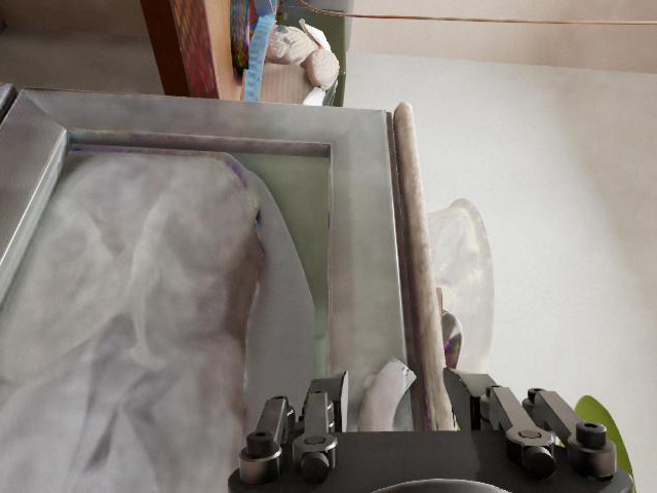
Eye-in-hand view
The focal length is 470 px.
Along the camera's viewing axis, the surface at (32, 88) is 17 inches out.
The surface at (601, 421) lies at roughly 11 inches from the camera.
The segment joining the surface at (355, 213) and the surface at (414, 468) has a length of 11 inches.
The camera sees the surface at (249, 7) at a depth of 23 inches.
